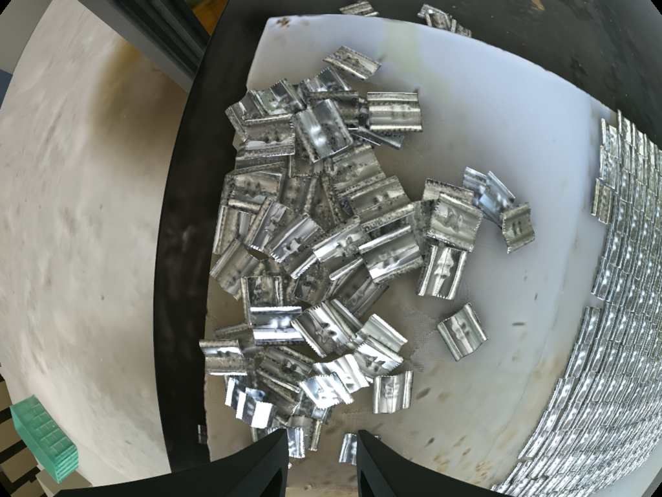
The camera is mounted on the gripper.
The silver clip at column 450, row 261: lateral and vertical shift needed to align the TCP in inches? Answer: 1.7 in to the right / 2.5 in up
Point column 286, row 9: lateral and vertical shift needed to align the TCP in inches? Answer: 0.9 in to the left / 8.1 in up
Point column 218, row 79: lateral and vertical shift needed to align the TCP in inches? Answer: 2.3 in to the left / 6.2 in up
Point column 269, row 44: lateral and vertical shift needed to align the TCP in inches? Answer: 0.9 in to the left / 6.0 in up
Say the depth of the silver clip at column 450, row 261. Measure in inches. Answer: 3.4 in
Is point column 286, row 9 beyond where the jaws end up after a 2 in advance along their pointing direction? True or false? Answer: false
How far forward is point column 218, row 79, measured from the fingertips along where the gripper points in inches? Answer: 1.5 in
